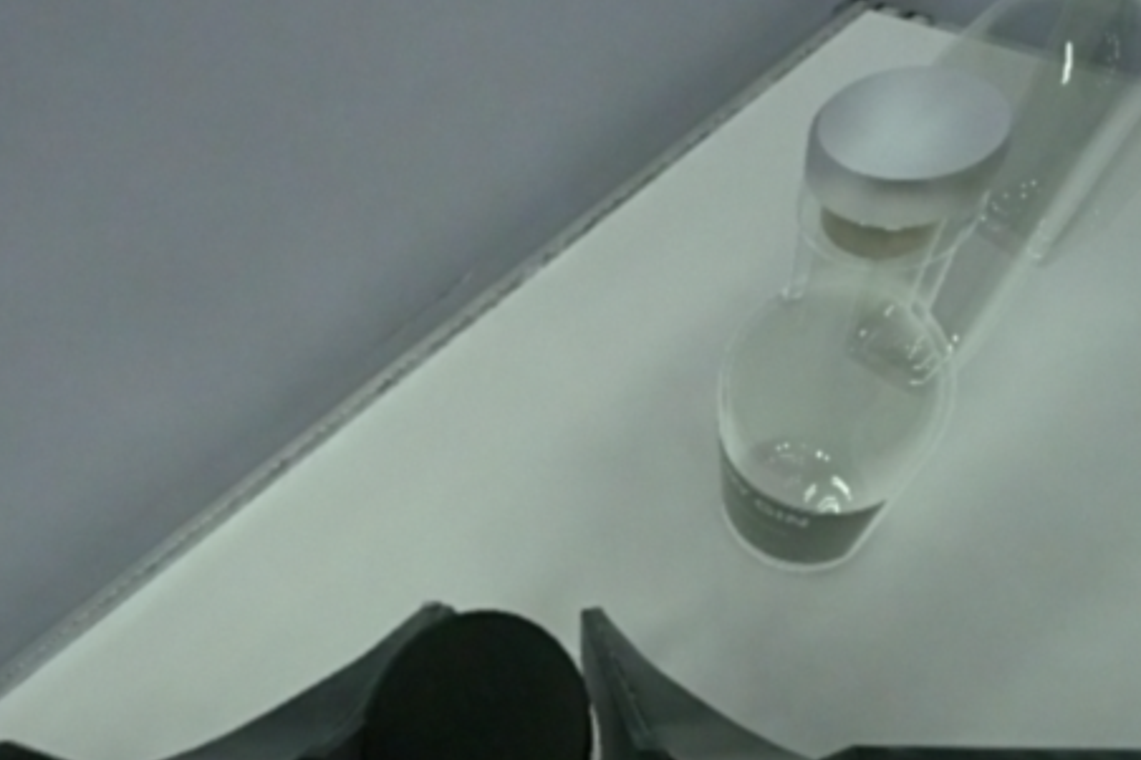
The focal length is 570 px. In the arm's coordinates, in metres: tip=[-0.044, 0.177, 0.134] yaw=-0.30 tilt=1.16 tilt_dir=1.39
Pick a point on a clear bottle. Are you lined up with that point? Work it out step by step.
Clear bottle: at (801, 473)
Going straight down, the gripper lands at: (633, 664)
Error right in the picture ≈ 0.078 m
Error up in the picture ≈ 0.044 m
Picture right, in the arm's axes = (cos(yaw), sin(yaw)) = (cos(-0.30), sin(-0.30)) = (0.955, -0.296)
Picture up, in the arm's axes = (-sin(yaw), cos(yaw)) = (0.296, 0.955)
Move = error right × picture right + error up × picture up = 0.078 × (0.955, -0.296) + 0.044 × (0.296, 0.955) = (0.088, 0.019) m
New position = tip + move = (-0.044, 0.177) + (0.088, 0.019) = (0.044, 0.196) m
Length of the move = √(0.088² + 0.019²) = 0.090 m
Lined up (within 0.02 m)? 0.090 ≥ 0.02, so no
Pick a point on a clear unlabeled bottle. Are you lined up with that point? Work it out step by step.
Clear unlabeled bottle: at (1086, 56)
Going straight down, the gripper lands at: (633, 664)
Error right in the picture ≈ 0.174 m
Error up in the picture ≈ 0.143 m
Picture right, in the arm's axes = (cos(yaw), sin(yaw)) = (cos(-0.30), sin(-0.30)) = (0.955, -0.296)
Picture up, in the arm's axes = (-sin(yaw), cos(yaw)) = (0.296, 0.955)
Move = error right × picture right + error up × picture up = 0.174 × (0.955, -0.296) + 0.143 × (0.296, 0.955) = (0.208, 0.085) m
New position = tip + move = (-0.044, 0.177) + (0.208, 0.085) = (0.164, 0.262) m
Length of the move = √(0.208² + 0.085²) = 0.225 m
Lined up (within 0.02 m)? 0.225 ≥ 0.02, so no
